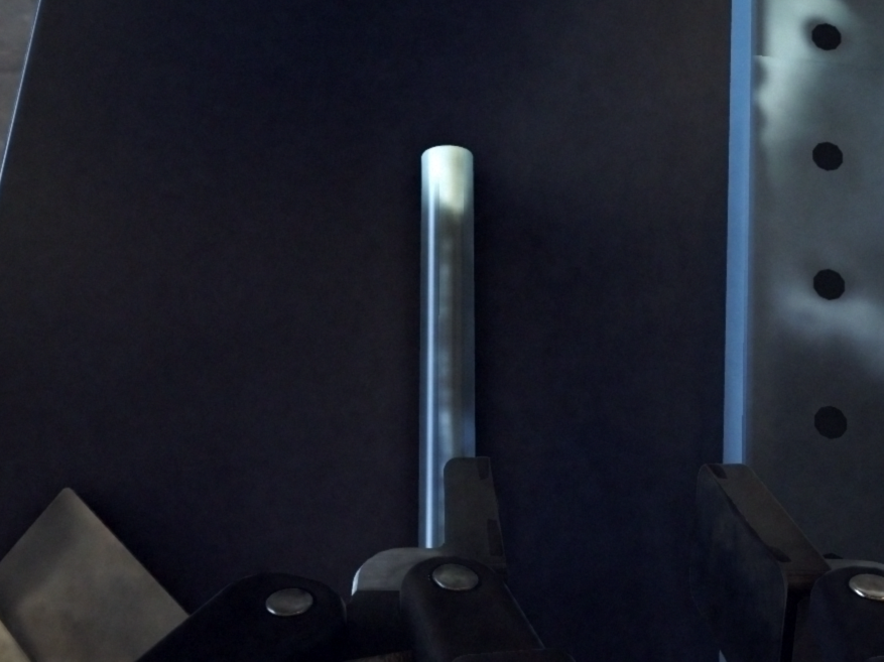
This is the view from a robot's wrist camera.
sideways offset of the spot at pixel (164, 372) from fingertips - left by 7.3 cm
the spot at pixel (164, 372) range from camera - 21.3 cm
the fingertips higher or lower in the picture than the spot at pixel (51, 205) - lower
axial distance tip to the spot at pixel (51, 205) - 5.9 cm
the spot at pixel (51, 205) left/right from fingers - left by 9.7 cm
